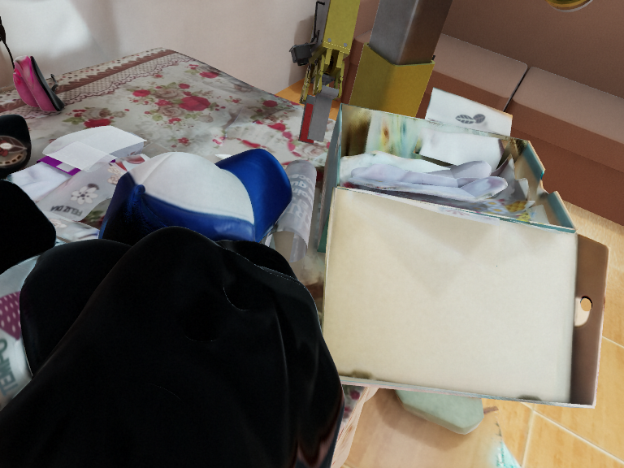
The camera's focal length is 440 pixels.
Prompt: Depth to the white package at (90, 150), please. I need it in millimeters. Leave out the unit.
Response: 666

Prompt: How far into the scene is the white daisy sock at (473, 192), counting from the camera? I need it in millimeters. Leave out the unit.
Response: 706

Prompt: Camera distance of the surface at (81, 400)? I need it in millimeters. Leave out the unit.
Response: 333

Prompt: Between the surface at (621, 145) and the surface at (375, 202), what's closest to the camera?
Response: surface at (375, 202)

